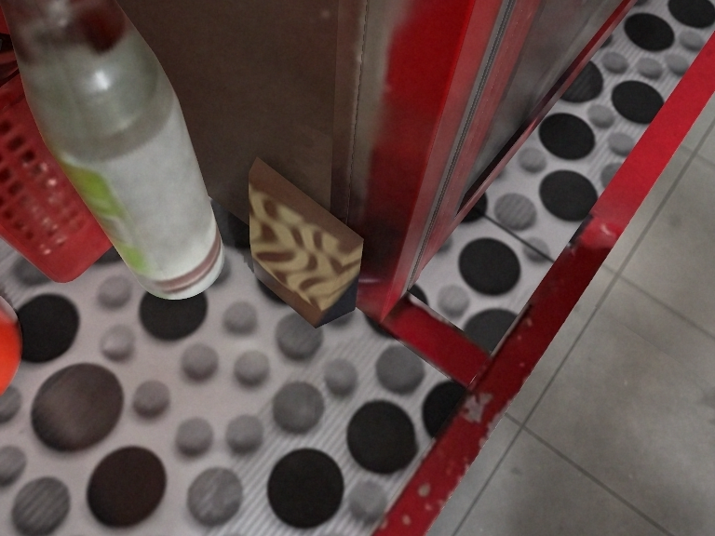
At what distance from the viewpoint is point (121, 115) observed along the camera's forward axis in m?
0.200

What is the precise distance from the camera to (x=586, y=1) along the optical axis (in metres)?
0.289

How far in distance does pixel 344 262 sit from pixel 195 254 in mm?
77

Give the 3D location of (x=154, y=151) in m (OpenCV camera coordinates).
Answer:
(-0.074, -0.042, 0.220)

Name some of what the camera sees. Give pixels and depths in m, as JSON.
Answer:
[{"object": "glass bottle", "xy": [91, 58], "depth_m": 0.182}, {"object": "brown patterned packet", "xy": [302, 270], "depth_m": 0.293}]

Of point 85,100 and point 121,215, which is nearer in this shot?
point 85,100

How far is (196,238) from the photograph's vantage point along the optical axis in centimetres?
28.8

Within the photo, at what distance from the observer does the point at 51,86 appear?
0.187m

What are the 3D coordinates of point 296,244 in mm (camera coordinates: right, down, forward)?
(-28, -11, 281)

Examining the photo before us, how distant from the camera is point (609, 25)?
397 mm

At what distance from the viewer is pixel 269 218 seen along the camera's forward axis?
0.280m

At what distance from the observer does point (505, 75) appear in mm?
213

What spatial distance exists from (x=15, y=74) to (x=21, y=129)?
2.8 cm

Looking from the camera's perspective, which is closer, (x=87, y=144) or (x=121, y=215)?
(x=87, y=144)

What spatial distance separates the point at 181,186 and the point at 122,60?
6.7 centimetres

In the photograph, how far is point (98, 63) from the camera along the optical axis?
185mm

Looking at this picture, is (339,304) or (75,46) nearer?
(75,46)
